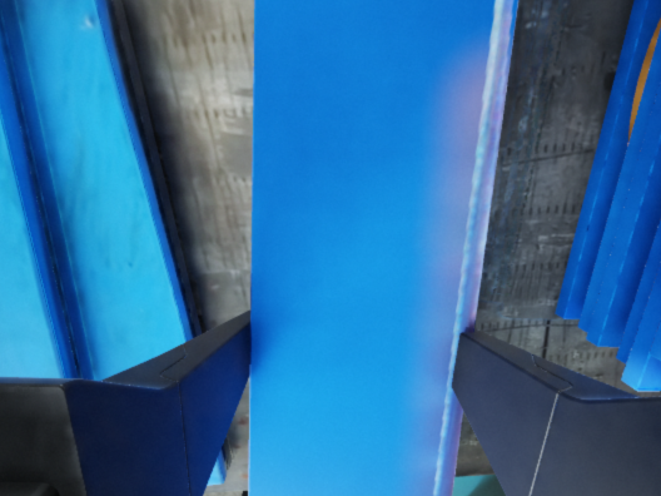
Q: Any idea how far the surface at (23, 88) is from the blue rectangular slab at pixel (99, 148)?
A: approx. 3.6 centimeters
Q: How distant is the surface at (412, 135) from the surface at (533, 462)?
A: approx. 8.2 centimeters
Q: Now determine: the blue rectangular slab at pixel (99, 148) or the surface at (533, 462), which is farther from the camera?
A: the blue rectangular slab at pixel (99, 148)
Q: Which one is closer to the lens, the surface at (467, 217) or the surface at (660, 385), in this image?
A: the surface at (467, 217)
